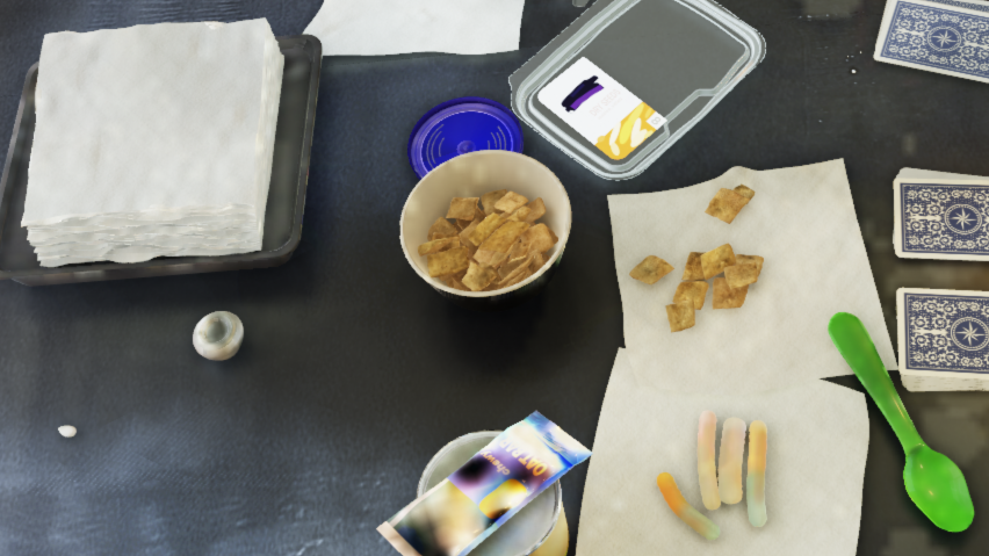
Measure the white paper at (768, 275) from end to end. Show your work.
Real span ≈ 16.4 cm
Opposite edges: (622, 299), (868, 259)
Apparent span = √((868 − 622)² + (299 − 259)²) = 249 px
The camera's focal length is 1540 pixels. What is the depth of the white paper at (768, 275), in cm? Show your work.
Distance from the camera = focal length × real span ÷ apparent span = 1540 × 16.4 ÷ 249 = 101.4 cm
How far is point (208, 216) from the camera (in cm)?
105.1
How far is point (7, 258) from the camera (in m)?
1.109
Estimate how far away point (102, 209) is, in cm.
104.2
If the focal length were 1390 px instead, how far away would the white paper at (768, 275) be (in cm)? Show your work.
Distance from the camera = focal length × real span ÷ apparent span = 1390 × 16.4 ÷ 249 = 91.6 cm
